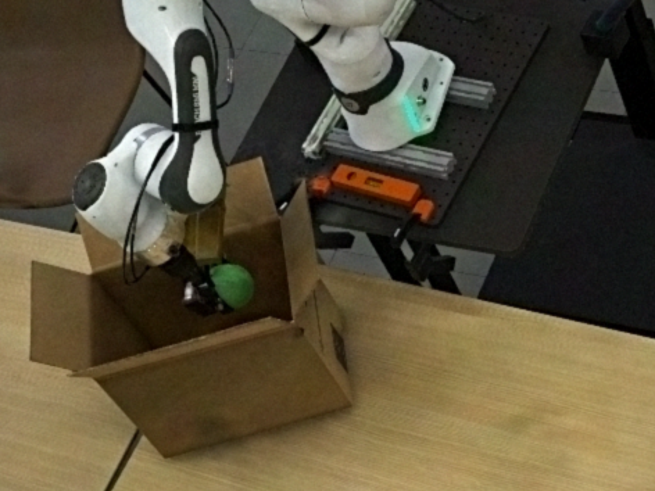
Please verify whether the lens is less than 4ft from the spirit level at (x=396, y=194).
No.
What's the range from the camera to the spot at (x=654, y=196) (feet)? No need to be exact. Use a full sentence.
From the viewpoint of this photo, the spot at (x=654, y=196) is 12ft away.
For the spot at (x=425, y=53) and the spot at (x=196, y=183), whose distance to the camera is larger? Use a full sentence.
Of the spot at (x=425, y=53) and the spot at (x=196, y=183), the more remote from the camera is the spot at (x=425, y=53).
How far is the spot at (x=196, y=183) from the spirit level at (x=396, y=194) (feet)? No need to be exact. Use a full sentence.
Going straight from the spot at (x=196, y=183) to the spirit level at (x=396, y=194) covers 2ft.
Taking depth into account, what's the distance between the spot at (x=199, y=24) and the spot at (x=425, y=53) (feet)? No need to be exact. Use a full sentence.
The vector from the spot at (x=199, y=24) to the spot at (x=425, y=53) has a length of 2ft.
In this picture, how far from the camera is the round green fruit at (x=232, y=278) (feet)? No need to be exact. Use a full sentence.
In camera coordinates, the round green fruit at (x=232, y=278) has a depth of 8ft.
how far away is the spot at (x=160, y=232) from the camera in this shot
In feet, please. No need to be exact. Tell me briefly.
The spot at (x=160, y=232) is at a depth of 8ft.
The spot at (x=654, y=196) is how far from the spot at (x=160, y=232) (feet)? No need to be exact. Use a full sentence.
Measured point to point, the spot at (x=160, y=232) and the spot at (x=654, y=196) are 5ft apart.
